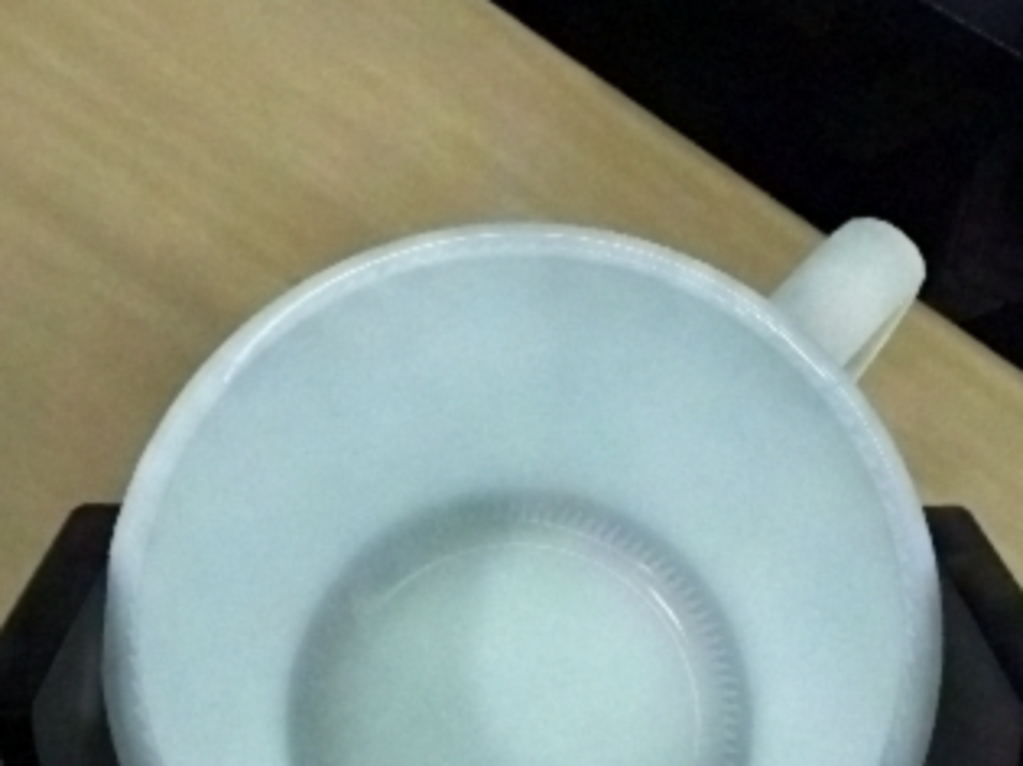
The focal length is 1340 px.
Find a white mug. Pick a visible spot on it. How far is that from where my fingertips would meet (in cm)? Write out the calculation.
Where the fingertips would meet: at (517, 532), depth ≈ 15.1 cm
White mug: at (615, 673), depth ≈ 20.6 cm
Forward = object depth - fingertip depth = 20.6 - 15.1 = 5.5 cm
Right of the fingertips ≈ 1.5 cm
Down from the fingertips ≈ 2.5 cm
Distance = √(forward² + right² + down²) = √(5.5² + 1.5² + 2.5²) = 6.2 cm
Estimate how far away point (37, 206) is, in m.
0.226
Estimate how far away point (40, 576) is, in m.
0.123
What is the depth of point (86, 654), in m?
0.118
